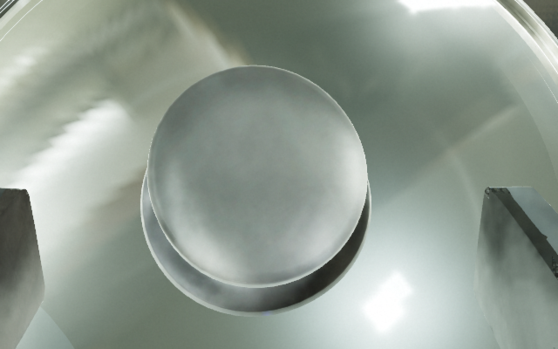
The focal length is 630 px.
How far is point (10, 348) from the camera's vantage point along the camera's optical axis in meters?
0.097

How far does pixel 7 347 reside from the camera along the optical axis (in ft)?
0.313

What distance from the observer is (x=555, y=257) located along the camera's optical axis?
0.081 m

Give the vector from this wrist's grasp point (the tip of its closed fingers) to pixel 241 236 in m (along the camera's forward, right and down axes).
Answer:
(0.001, -0.003, 0.004)

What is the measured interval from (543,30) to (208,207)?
0.115 m

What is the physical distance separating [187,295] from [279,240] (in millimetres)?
37

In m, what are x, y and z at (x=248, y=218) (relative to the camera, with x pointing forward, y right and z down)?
(0.118, -0.006, 0.008)

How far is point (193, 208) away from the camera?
0.119 meters

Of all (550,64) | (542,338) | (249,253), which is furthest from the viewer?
(550,64)

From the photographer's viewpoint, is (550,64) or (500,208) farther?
(550,64)

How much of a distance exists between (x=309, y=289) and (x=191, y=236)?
0.112 feet

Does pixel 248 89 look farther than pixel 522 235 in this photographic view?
Yes

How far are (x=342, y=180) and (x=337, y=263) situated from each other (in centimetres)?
2.7

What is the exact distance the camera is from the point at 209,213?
11.9 centimetres

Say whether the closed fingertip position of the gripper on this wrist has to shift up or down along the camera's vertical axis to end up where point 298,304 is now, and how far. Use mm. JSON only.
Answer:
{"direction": "down", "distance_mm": 22}

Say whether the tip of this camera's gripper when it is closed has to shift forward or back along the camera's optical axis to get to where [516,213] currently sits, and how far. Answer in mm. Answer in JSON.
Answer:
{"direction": "back", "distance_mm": 24}

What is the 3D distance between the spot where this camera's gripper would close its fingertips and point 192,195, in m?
0.014

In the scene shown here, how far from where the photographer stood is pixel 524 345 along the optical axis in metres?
0.089

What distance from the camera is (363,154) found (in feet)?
0.407

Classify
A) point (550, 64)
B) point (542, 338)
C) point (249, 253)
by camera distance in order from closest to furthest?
point (542, 338)
point (249, 253)
point (550, 64)

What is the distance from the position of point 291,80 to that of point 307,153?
0.051 feet

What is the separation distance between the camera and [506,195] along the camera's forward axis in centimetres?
10.0

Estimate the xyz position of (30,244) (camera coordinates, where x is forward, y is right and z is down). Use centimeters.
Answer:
(10.5, -4.1, 1.2)

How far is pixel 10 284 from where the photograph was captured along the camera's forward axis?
0.317 ft

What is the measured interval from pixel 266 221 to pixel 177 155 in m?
0.022

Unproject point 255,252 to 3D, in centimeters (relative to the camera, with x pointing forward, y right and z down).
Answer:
(11.7, -0.4, 1.4)

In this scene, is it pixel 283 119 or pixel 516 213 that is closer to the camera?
pixel 516 213
